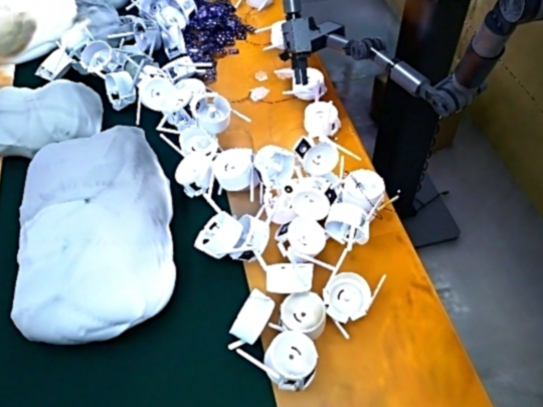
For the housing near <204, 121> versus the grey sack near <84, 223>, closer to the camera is the grey sack.
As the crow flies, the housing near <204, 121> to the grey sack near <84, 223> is 40 cm.
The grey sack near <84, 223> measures 33 cm across.
